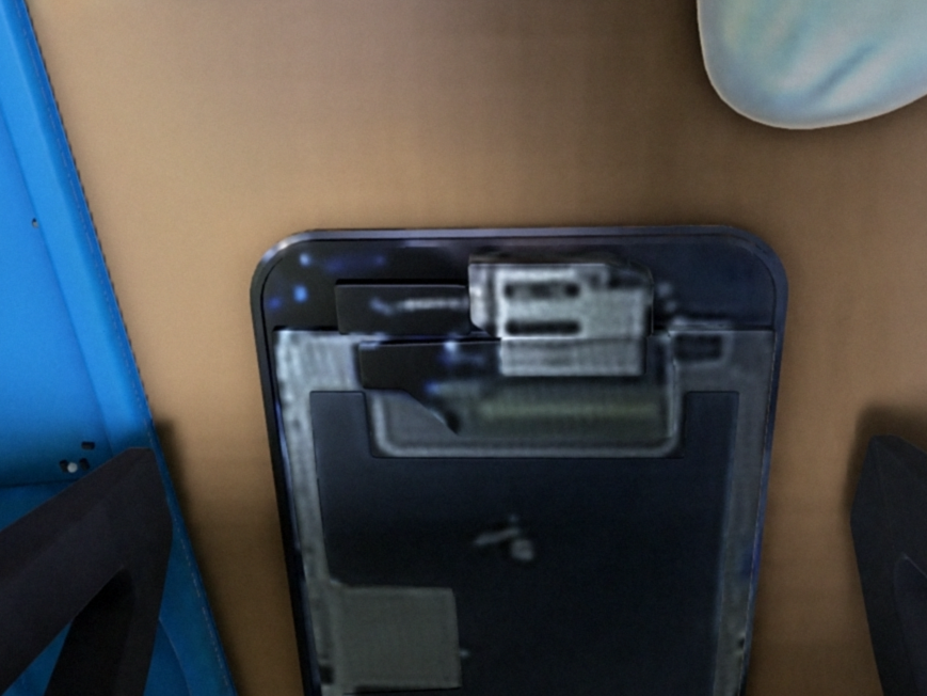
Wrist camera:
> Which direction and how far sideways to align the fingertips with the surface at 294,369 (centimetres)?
Compared with the fingertips, the surface at 294,369 sits off to the side by 2.6 centimetres to the left.
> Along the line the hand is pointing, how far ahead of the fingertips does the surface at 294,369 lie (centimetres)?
The fingertips would draw even with the surface at 294,369 after a forward move of 1.0 centimetres.
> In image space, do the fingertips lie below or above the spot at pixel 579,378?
In the picture, the fingertips are below the spot at pixel 579,378.
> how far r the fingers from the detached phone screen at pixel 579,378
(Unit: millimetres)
From the end effector fingertips to the detached phone screen at pixel 579,378 it is 15 millimetres.
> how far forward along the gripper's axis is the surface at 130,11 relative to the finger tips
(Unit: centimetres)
Projected onto the approach axis, the distance from the fingertips to the surface at 130,11 comes to 2.0 centimetres.
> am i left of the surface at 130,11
no
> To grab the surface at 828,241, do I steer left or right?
The surface at 828,241 lies to the gripper's right.
